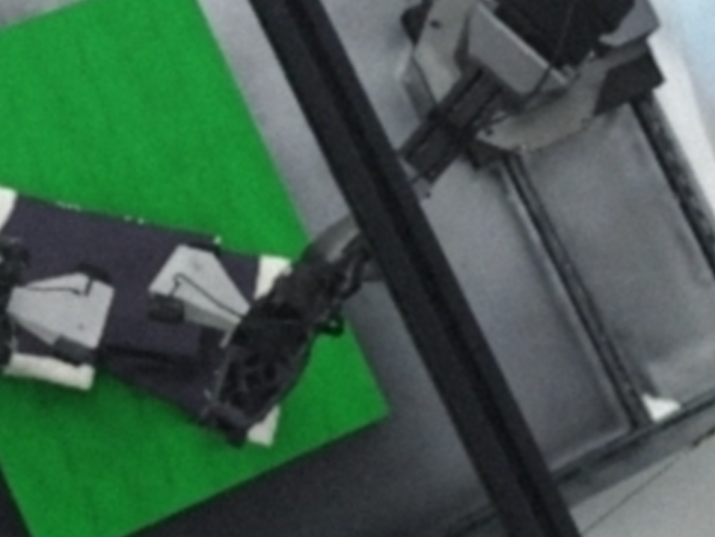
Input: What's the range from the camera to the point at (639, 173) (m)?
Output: It's roughly 1.66 m from the lens.
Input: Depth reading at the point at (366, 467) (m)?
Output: About 1.55 m.
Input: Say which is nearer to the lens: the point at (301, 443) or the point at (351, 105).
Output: The closer one is the point at (351, 105).
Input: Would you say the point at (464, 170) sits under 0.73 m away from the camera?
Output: No
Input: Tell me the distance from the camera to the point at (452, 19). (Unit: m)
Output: That's 1.61 m.
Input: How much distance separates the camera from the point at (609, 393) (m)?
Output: I'd estimate 1.61 m.
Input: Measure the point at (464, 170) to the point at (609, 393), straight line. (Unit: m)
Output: That's roughly 0.29 m.
